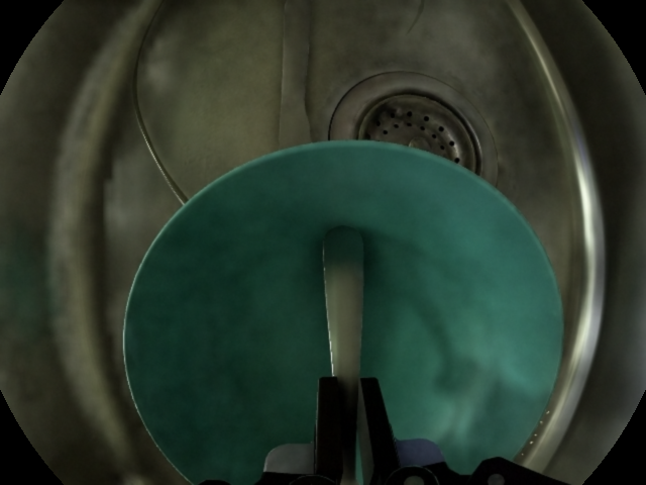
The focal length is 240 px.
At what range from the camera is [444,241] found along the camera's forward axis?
0.10 metres

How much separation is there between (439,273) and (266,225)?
0.08 m

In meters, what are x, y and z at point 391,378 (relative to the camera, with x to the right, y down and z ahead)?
(0.038, 0.076, 0.118)

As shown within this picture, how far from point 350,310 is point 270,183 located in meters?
0.05

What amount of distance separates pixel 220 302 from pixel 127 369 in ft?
0.18

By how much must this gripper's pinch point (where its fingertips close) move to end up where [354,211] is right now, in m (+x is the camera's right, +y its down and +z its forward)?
(0.005, -0.069, 0.023)

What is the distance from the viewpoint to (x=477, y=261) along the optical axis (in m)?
0.09

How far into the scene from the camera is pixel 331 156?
0.217ft

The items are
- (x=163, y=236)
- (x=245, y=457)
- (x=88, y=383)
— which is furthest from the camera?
(x=88, y=383)

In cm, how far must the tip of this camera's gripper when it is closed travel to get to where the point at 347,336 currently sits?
2.3

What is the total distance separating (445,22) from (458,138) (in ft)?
0.36

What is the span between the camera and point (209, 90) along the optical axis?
0.435 feet

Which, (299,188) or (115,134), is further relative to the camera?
(115,134)

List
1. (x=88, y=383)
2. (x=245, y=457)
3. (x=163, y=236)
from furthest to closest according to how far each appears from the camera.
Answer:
(x=88, y=383)
(x=245, y=457)
(x=163, y=236)

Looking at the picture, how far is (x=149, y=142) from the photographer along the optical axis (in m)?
0.13

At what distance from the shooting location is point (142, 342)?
7.1 cm

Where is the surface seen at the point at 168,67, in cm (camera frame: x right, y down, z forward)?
(-12.6, -14.2, 13.4)

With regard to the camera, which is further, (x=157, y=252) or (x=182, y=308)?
(x=182, y=308)

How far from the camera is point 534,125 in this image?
116 mm

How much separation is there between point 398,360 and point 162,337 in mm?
117

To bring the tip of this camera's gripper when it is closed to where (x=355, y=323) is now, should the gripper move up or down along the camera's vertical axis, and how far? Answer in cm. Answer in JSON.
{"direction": "up", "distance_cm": 2.6}

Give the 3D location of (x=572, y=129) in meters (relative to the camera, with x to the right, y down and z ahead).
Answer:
(0.179, -0.081, 0.095)

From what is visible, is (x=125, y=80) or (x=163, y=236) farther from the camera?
(x=125, y=80)

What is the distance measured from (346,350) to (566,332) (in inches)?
6.46

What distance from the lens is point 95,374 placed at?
12.5 cm

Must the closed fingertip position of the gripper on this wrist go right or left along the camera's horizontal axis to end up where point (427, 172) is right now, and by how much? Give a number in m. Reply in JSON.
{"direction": "right", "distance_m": 0.023}

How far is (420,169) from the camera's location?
0.07 metres
